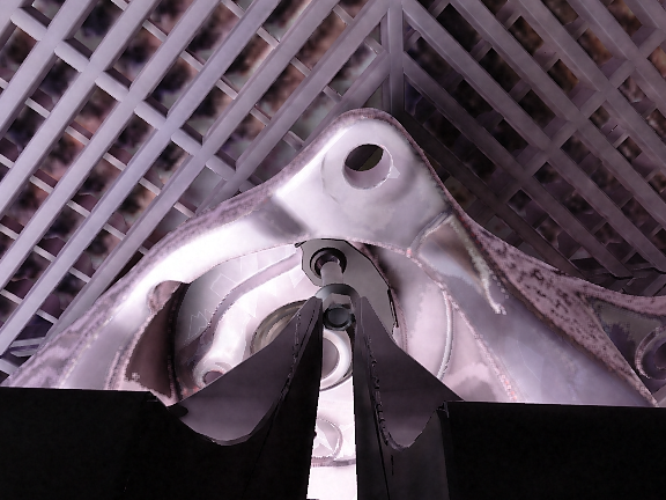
Query: Pixel (x=411, y=196) is how far from the camera? Reply in plain English.
Result: The distance between the camera and pixel (x=411, y=196) comes out to 150 mm.
Query: Could you work out the distance between pixel (x=259, y=211) and pixel (x=276, y=280)? Reply in plain English.
Result: The straight-line distance between pixel (x=259, y=211) and pixel (x=276, y=280) is 40 mm.
Query: Please report the distance between the lens and pixel (x=571, y=184). Reply in plain English.
Result: The distance between the lens and pixel (x=571, y=184) is 217 mm.
Query: What's the distance from my viewpoint to pixel (x=259, y=211)? Reply in plain English.
Result: Pixel (x=259, y=211) has a depth from the camera of 146 mm.
Query: Which of these is closer to the viewer: pixel (x=276, y=280) or pixel (x=359, y=176)? Reply in plain English.
Result: Between pixel (x=359, y=176) and pixel (x=276, y=280), the nearer to the camera turns out to be pixel (x=359, y=176).
Query: I need to know which is nearer the camera, pixel (x=121, y=379) or pixel (x=361, y=34). Reply in plain English.
Result: Between pixel (x=121, y=379) and pixel (x=361, y=34), the one closer to the camera is pixel (x=121, y=379).
Query: What's the spatial distance between pixel (x=359, y=176) and pixel (x=121, y=379)? Reply in plain English.
Result: Pixel (x=121, y=379) lies at a distance from pixel (x=359, y=176) of about 79 mm.
